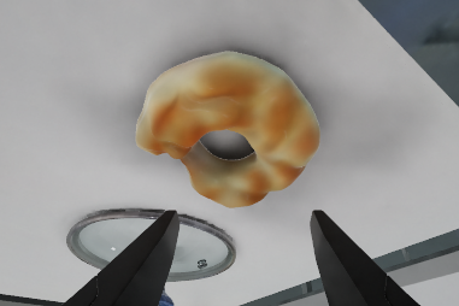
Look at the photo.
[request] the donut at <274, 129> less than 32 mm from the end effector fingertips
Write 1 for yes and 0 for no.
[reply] 0
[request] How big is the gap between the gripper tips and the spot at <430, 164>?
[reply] 151 mm
